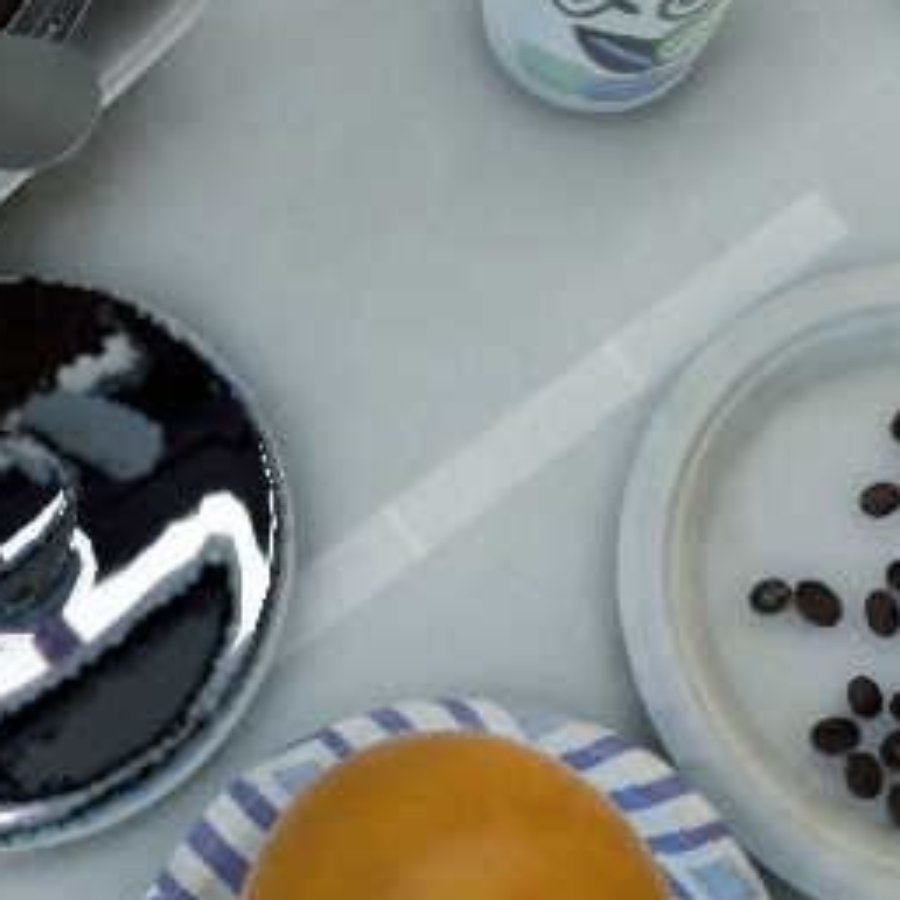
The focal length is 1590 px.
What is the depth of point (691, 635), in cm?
36.2
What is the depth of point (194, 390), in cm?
37.1
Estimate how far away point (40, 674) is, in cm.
34.6
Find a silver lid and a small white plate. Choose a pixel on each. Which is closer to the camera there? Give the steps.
Silver lid: at (75, 611), depth ≈ 35.0 cm
Small white plate: at (800, 435), depth ≈ 38.7 cm
Depths: 35.0 < 38.7
Closer: silver lid
